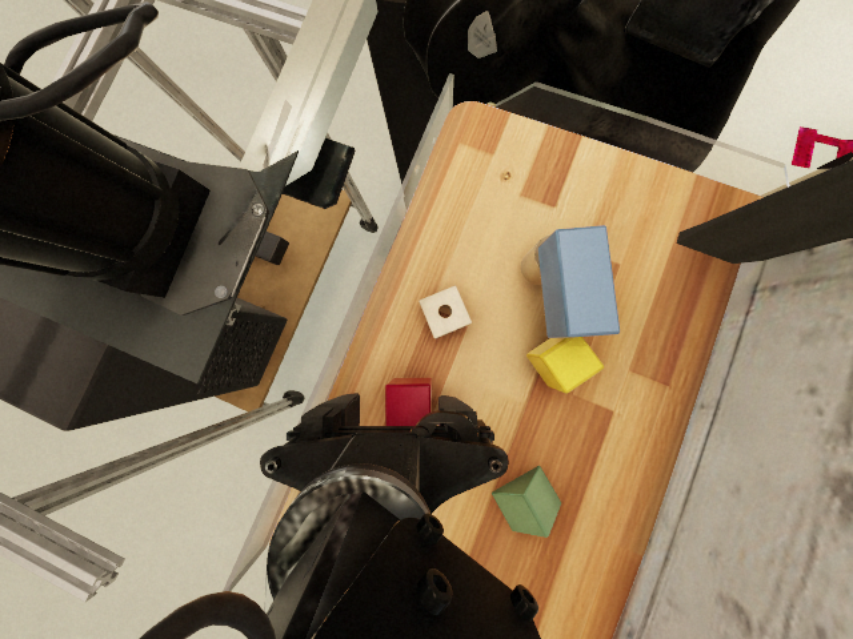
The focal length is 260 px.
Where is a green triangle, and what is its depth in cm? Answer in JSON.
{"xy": [531, 505], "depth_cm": 16.7}
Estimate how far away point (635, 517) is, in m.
0.18
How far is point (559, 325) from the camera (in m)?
0.15
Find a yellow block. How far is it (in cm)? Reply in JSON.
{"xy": [561, 365], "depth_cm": 16.4}
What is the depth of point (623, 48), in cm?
25.2
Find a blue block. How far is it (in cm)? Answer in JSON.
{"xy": [568, 308], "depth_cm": 13.9}
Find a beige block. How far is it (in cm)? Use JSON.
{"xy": [455, 321], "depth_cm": 18.6}
